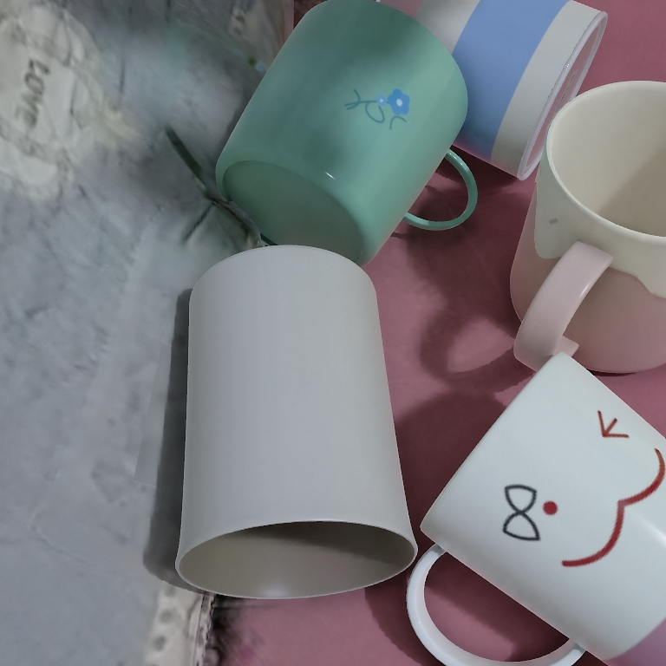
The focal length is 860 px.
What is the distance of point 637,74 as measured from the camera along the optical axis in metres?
0.462

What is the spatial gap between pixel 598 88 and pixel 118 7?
21.2cm

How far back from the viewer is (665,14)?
46.5 centimetres

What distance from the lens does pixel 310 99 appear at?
343mm

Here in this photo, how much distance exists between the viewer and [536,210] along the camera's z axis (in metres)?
0.330

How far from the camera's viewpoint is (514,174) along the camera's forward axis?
1.372 ft

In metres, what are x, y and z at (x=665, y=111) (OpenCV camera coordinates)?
(0.132, -0.088, 0.341)

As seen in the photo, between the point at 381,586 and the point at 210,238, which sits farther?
the point at 210,238

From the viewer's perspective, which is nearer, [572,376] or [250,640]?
[572,376]

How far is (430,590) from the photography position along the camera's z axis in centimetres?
32.1

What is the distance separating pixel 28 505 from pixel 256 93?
0.624ft

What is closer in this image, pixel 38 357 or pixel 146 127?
pixel 38 357

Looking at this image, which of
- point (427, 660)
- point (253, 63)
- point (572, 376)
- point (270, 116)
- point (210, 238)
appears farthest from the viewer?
point (253, 63)

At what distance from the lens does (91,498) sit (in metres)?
0.305

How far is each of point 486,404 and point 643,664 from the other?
0.123 meters

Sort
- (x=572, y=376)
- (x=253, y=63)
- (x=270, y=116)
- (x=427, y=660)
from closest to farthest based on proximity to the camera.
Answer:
(x=572, y=376)
(x=427, y=660)
(x=270, y=116)
(x=253, y=63)

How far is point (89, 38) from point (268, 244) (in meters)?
0.117

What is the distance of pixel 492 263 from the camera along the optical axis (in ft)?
1.299

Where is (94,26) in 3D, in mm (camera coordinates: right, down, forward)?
(-103, -132, 371)

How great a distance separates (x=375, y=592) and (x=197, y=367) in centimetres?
10.8

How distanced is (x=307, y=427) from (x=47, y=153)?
6.18 inches

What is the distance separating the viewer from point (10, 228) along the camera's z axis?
31.7 cm

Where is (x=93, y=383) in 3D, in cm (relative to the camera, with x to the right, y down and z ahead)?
(-8.9, 1.9, 31.9)
